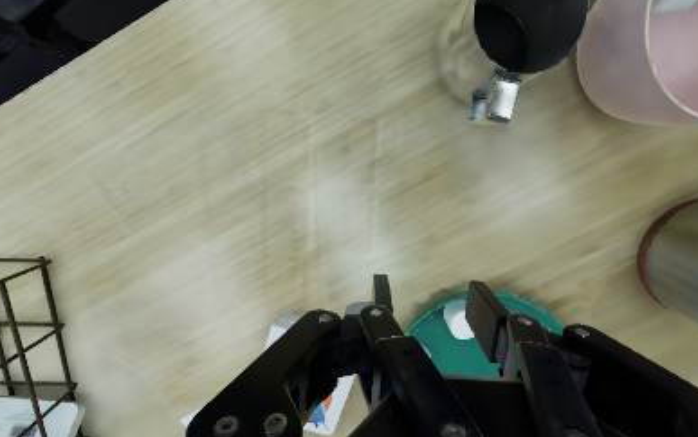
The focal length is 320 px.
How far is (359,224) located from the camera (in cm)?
30.5

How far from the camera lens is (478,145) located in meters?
0.282

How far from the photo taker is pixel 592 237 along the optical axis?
0.292 metres

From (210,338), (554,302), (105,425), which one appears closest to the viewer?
(554,302)

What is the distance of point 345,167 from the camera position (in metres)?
0.294

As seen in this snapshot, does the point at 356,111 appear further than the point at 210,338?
No

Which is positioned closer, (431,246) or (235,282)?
(431,246)

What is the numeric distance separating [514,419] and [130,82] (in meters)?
0.351

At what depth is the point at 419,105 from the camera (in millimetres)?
279

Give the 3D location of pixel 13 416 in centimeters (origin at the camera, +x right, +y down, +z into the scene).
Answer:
(-31.9, 19.0, 34.0)

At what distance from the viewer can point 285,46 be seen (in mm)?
277

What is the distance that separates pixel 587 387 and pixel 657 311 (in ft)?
0.975

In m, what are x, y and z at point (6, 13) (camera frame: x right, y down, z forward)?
(-0.321, -0.194, 0.339)

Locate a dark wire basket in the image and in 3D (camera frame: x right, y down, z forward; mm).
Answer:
(45,262), at (-270, 40, 318)

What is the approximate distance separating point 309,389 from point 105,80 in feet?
1.035

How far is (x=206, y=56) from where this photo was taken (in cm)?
28.4

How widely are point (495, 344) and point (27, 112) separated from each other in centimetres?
40.2

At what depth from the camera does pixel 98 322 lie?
34.3 cm
